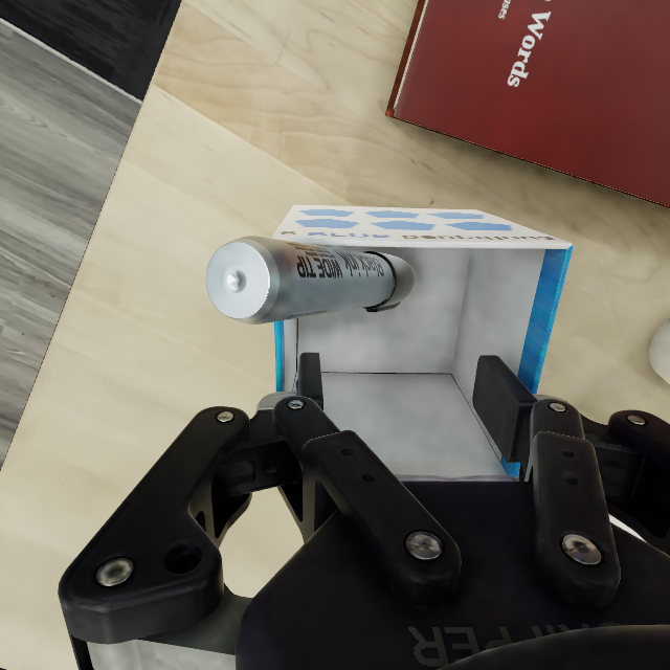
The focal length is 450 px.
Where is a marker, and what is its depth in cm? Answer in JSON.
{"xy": [339, 275], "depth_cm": 12.9}
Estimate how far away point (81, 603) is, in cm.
6.7
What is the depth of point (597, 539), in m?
0.075
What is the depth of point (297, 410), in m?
0.119
